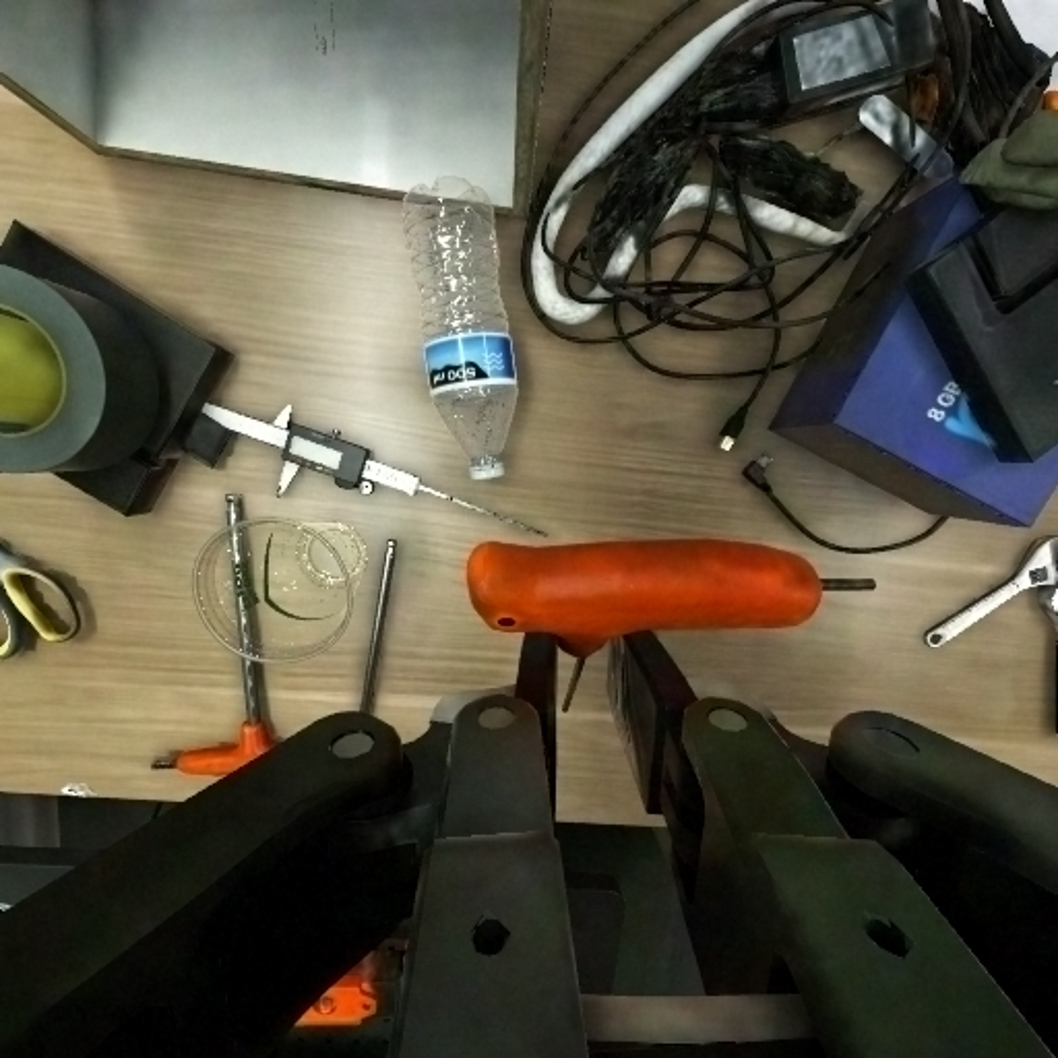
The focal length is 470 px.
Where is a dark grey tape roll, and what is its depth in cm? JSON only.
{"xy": [118, 379], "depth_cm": 30.9}
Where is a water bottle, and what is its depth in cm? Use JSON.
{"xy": [453, 242], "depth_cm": 30.4}
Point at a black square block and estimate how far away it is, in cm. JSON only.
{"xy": [120, 488], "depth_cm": 35.6}
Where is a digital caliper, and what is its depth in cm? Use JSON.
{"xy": [315, 457], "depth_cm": 37.0}
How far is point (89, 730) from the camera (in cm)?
41.2
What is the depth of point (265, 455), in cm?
38.2
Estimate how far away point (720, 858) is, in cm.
5.1
